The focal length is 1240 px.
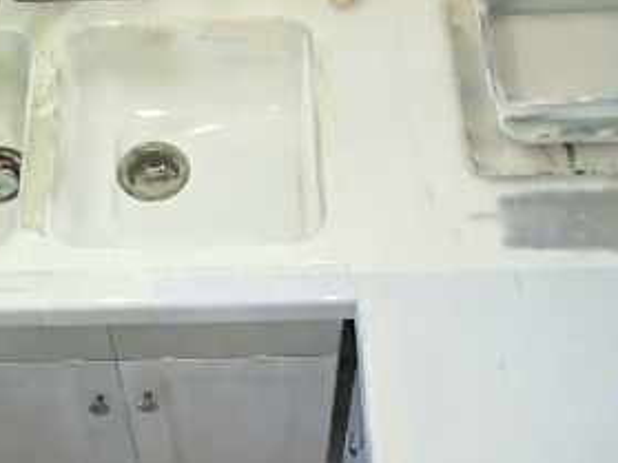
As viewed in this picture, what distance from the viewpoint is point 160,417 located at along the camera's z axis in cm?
197.6

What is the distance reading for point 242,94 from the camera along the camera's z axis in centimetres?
201.5

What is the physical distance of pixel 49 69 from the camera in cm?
183.5

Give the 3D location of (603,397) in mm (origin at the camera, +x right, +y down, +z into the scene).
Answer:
(361, 205, 1577)

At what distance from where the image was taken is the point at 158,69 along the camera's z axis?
1.972 meters

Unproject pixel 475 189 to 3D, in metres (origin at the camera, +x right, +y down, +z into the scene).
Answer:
(0.227, -0.058, 1.740)

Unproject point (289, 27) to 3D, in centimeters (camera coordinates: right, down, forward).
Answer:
(-3.1, -31.4, 191.1)

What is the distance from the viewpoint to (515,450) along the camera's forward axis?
1.535 m

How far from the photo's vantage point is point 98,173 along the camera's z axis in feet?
6.341

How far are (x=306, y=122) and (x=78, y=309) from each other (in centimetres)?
50.0

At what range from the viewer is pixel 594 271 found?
167.5 centimetres

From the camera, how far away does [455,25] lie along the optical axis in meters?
1.891

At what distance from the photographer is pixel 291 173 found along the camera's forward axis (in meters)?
1.957
